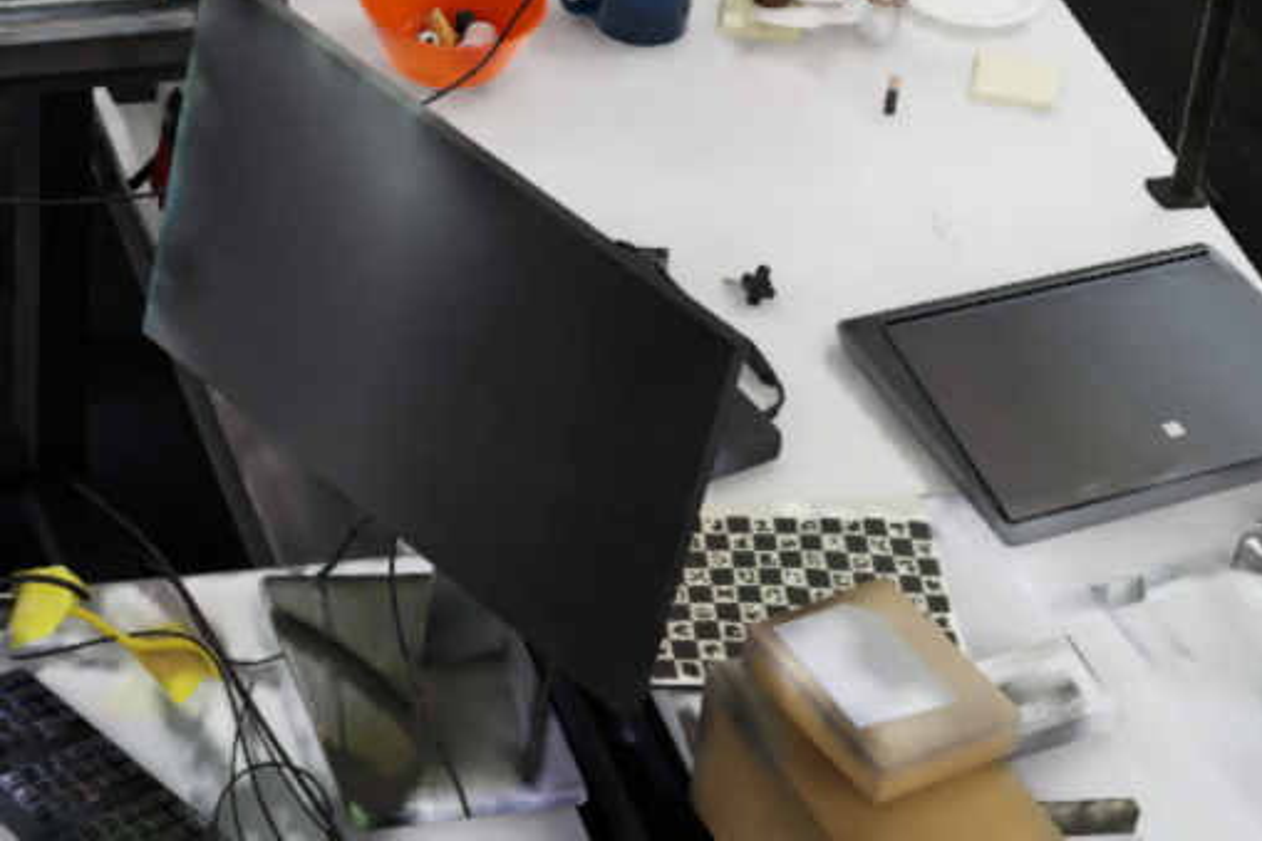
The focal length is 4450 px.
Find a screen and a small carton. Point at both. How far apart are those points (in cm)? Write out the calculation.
Screen: at (598, 420), depth ~ 307.1 cm
Small carton: at (846, 656), depth ~ 325.6 cm
Offset across the image ~ 25.0 cm
Depth offset = 325.6 - 307.1 = 18.5 cm
Straight-line distance = sqrt(offset across the image**2 + depth offset**2) = sqrt(25.0**2 + 18.5**2) = 31.1 cm
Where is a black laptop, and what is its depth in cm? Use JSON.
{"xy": [1171, 380], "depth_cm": 383.4}
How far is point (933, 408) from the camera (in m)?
3.763
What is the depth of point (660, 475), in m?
3.040
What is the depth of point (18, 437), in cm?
448.2
